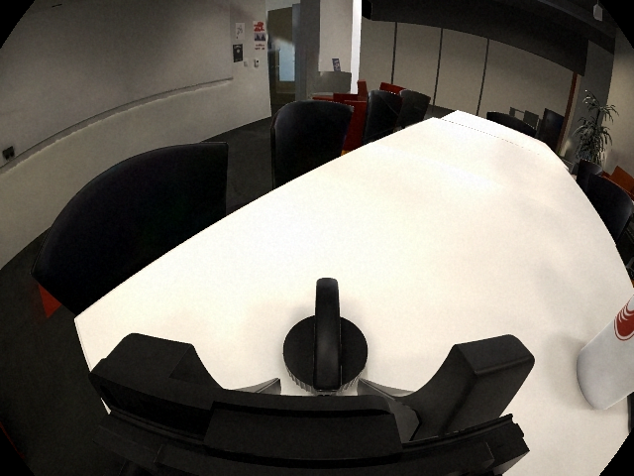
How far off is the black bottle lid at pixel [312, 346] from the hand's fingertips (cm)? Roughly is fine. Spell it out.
Five centimetres.
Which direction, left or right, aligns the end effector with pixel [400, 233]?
Right.
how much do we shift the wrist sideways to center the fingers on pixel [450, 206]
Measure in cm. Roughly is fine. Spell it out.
Right: twenty-three centimetres.
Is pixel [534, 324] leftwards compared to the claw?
No.
